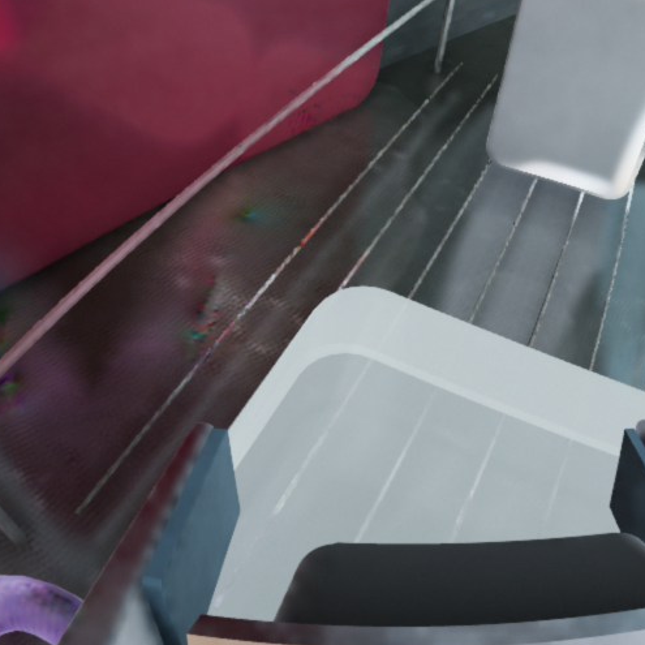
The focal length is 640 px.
If I'm looking through this camera, how far away is the white tub @ (602, 35)?
a) 27 cm
b) 39 cm
a
If I'm looking through this camera, how far away is the surface at (52, 236)?
a) 216 cm
b) 110 cm
c) 29 cm
d) 57 cm
c
If I'm looking through this camera, how far away is the surface at (22, 607)?
a) 12 cm
b) 4 cm
c) 2 cm
d) 7 cm
a
If I'm looking through this camera, how far away is the surface at (72, 51)?
a) 23 cm
b) 46 cm
a
If I'm looking through this camera, how far away is the surface at (364, 611)?
a) 3 cm
b) 1 cm
a
If I'm looking through this camera, how far away is the surface at (13, 159)?
a) 44 cm
b) 14 cm
c) 25 cm
d) 8 cm
c
